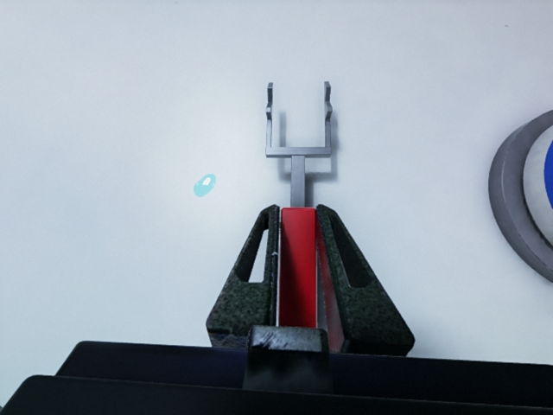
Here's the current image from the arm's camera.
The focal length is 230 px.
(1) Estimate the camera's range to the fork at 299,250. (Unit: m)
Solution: Approximately 0.110 m.
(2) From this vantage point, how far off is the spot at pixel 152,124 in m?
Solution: I'd say 0.167 m.
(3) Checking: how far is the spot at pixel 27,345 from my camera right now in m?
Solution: Somewhere near 0.142 m.
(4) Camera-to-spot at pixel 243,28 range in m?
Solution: It's roughly 0.179 m from the lens.
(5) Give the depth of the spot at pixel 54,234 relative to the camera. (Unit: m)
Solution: Close to 0.155 m.
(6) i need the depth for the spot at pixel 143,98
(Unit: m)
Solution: Looks like 0.172 m.
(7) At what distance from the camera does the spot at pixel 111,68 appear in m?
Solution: Somewhere near 0.179 m.
